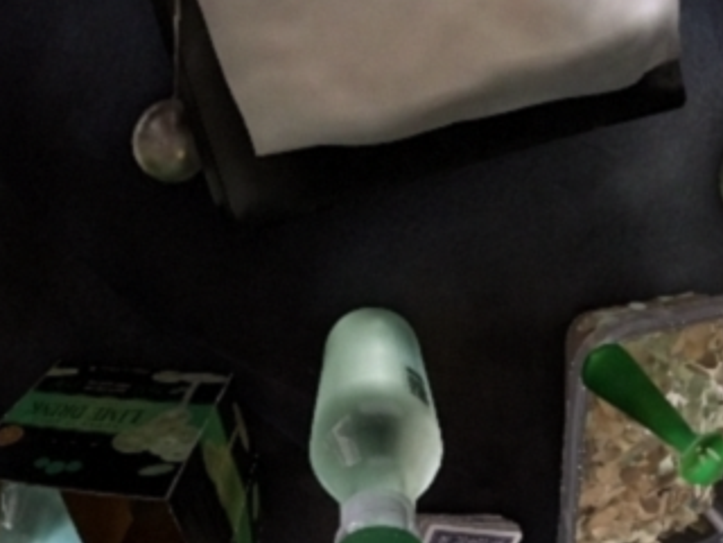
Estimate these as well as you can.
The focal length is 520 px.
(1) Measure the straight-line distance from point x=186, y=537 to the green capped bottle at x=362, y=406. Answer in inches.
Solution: It comes to 3.5 in.
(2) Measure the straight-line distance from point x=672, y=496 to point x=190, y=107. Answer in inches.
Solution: It comes to 12.8 in.
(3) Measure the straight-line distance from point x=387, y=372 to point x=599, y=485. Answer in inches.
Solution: It comes to 6.0 in.
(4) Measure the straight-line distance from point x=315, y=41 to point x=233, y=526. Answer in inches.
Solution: It comes to 8.4 in.
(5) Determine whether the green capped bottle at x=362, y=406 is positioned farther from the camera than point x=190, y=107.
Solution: no
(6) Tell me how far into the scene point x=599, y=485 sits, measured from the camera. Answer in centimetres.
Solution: Somewhere near 24.7 cm.
